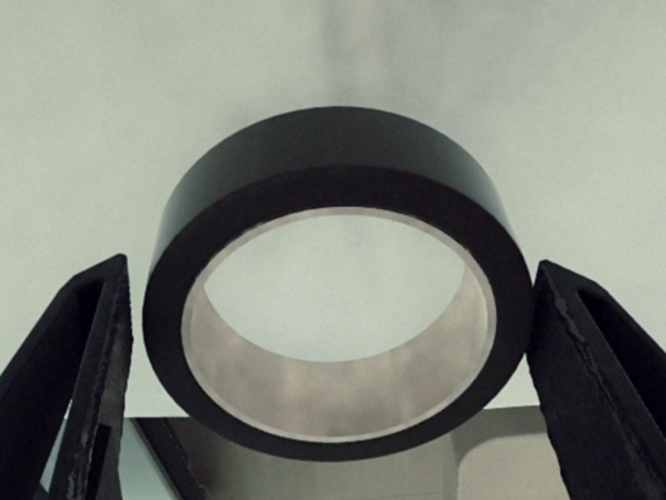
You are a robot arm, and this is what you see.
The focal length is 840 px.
> Say the depth of the point at (494, 279).
1. 5cm
2. 3cm
3. 11cm
4. 1cm
3
> I need to know: is the point at (498, 448) over 20cm from the camera?
1. Yes
2. No
1
> What's the depth to the point at (455, 466)?
1. 32cm
2. 14cm
3. 9cm
4. 21cm
1
> Find the distance between the point at (95, 453) and the camera.
1. 18cm
2. 8cm
3. 4cm
4. 2cm
2
